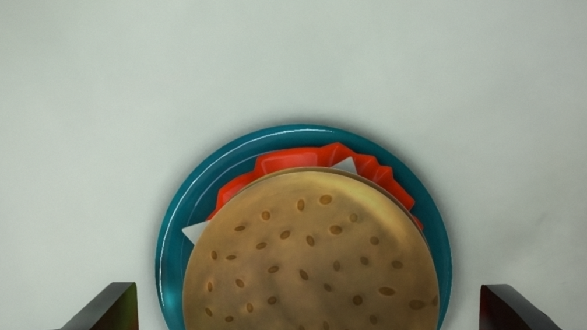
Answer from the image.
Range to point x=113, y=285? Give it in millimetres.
I'd say 138 millimetres.
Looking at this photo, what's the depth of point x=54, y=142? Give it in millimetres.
200 millimetres, roughly.
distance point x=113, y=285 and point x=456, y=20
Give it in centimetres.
It's about 13.9 centimetres.
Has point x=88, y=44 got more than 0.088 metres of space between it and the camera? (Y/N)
Y
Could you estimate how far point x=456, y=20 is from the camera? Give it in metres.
Depth: 0.195 metres.
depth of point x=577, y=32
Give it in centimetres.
Its depth is about 19.4 centimetres.
